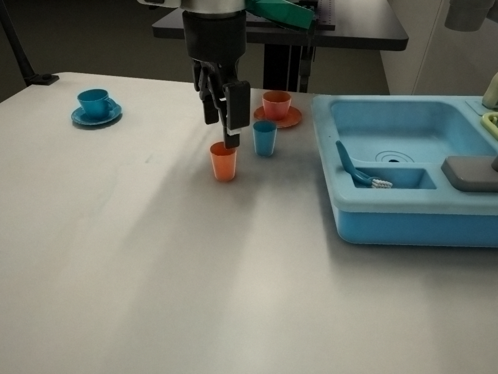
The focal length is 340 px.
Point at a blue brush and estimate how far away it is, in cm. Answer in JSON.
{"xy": [346, 164], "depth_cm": 39.8}
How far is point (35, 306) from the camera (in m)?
0.374
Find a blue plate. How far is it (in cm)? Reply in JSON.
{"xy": [80, 118], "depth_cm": 68.9}
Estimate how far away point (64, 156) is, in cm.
59.5
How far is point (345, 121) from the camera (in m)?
0.572
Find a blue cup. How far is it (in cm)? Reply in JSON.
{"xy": [267, 140], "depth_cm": 56.8}
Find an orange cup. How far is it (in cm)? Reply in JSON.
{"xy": [223, 162], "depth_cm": 51.2}
